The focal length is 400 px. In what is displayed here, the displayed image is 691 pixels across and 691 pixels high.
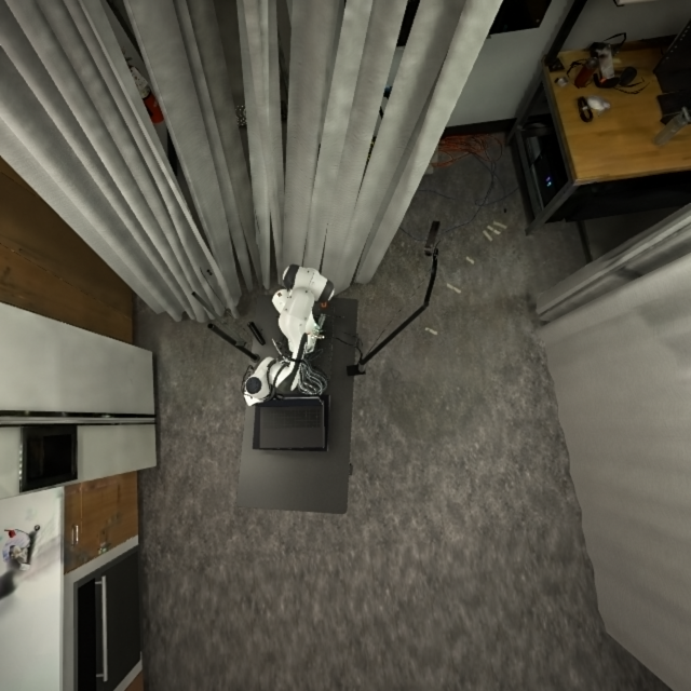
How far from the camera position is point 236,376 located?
3.10m

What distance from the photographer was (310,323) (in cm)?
191.2

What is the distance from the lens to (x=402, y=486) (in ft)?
9.63

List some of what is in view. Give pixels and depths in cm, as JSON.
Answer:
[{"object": "wooden kitchen cabinet", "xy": [69, 507], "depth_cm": 220.1}, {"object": "laptop", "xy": [296, 416], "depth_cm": 210.8}, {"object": "black box", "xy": [327, 406], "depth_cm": 215.4}]

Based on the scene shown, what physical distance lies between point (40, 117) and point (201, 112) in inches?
19.71

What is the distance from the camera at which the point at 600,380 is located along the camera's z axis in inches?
95.94

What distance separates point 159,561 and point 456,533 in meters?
2.15

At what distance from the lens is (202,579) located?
2865 millimetres

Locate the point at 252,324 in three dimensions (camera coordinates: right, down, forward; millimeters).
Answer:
(-540, -122, 2310)

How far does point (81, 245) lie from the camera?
101.70 inches

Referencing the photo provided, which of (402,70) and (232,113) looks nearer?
(402,70)

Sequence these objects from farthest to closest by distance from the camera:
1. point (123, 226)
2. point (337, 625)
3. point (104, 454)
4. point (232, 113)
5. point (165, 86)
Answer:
point (337, 625), point (104, 454), point (123, 226), point (232, 113), point (165, 86)

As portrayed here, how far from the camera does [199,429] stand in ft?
9.99

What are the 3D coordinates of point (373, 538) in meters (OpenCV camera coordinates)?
(0.198, 1.389, 2.880)

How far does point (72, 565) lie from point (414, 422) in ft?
7.39

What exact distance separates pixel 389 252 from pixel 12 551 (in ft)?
9.75

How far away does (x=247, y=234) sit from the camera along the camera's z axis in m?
2.28
